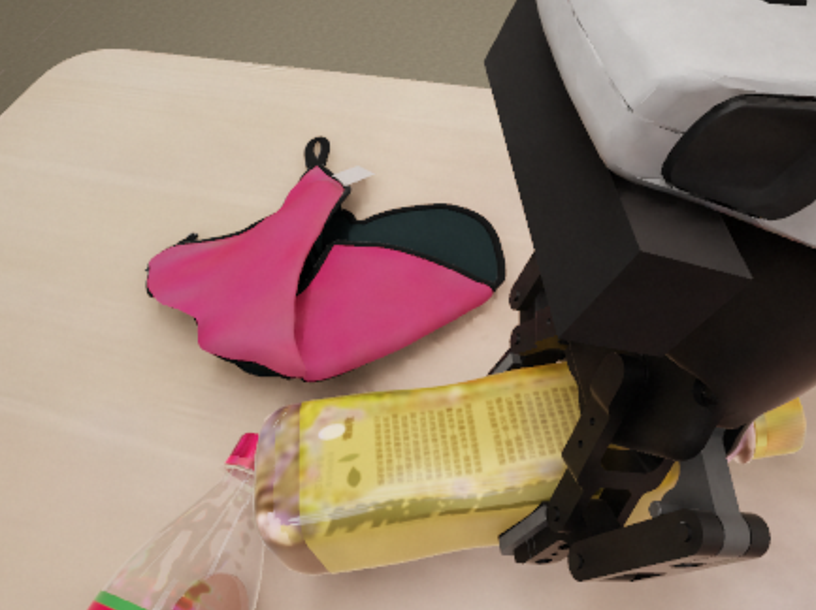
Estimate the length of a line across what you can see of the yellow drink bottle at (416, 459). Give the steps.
Physical size ≈ 6.6 cm
Opposite edges: (406, 389), (431, 554)
Size in pixels = √((431 − 406)² + (554 − 389)²) = 167 px
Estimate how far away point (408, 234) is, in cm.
43.6
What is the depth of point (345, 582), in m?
0.315
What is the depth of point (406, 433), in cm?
25.4
